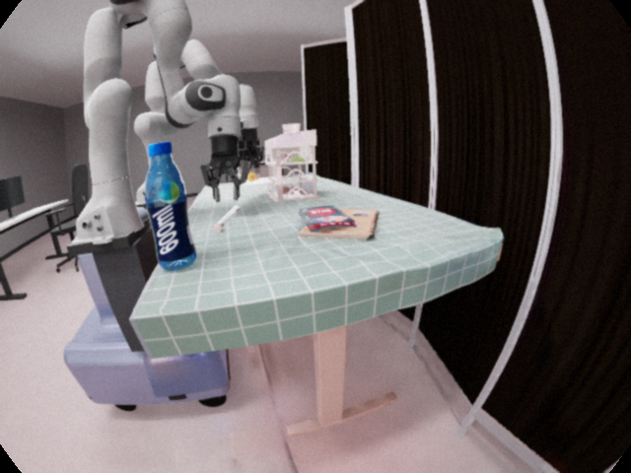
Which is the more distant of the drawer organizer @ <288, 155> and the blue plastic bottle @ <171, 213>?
drawer organizer
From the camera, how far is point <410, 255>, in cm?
42.2
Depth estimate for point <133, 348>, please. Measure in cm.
59.9
